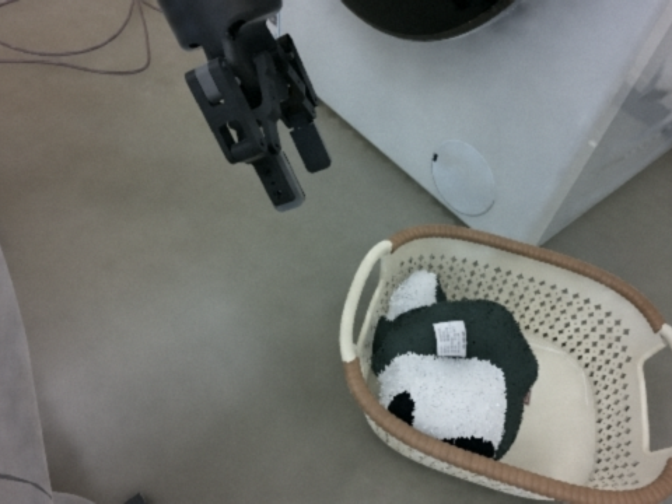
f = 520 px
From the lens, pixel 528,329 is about 572 millimeters away.
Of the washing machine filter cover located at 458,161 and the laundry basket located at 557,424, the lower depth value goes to the laundry basket.
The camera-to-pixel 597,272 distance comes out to 502 millimeters.
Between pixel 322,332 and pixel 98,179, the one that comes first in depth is pixel 322,332.
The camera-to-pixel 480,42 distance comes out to 521 millimeters.
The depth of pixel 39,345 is 535 millimeters.
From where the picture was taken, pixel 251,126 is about 314 millimeters away.
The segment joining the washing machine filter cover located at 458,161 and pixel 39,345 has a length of 495 millimeters.
